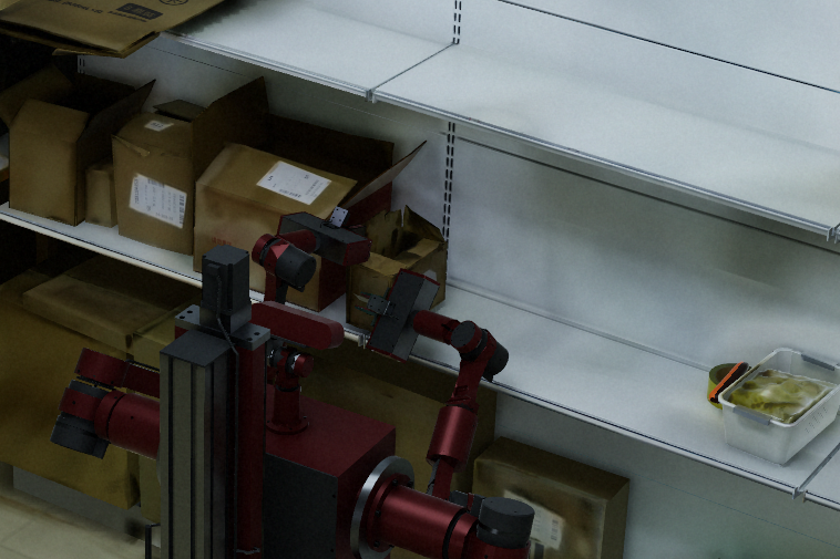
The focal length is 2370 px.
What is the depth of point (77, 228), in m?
4.777
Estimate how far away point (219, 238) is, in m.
4.579
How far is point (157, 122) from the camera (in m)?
4.711
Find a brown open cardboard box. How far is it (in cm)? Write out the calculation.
Pixel: (58, 143)
Opposite edges: (36, 215), (77, 71)
Apparent size = √((77 - 36)² + (215 - 71)²) = 150 px
True size ≈ 32.6 cm
Depth = focal length · true size / apparent size = 2370 · 32.6 / 150 = 515.1 cm
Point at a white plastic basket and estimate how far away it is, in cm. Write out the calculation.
Pixel: (760, 436)
Opposite edges: (752, 367), (814, 438)
Apparent size = √((814 - 752)² + (438 - 367)²) = 94 px
True size ≈ 16.6 cm
Depth = focal length · true size / apparent size = 2370 · 16.6 / 94 = 418.5 cm
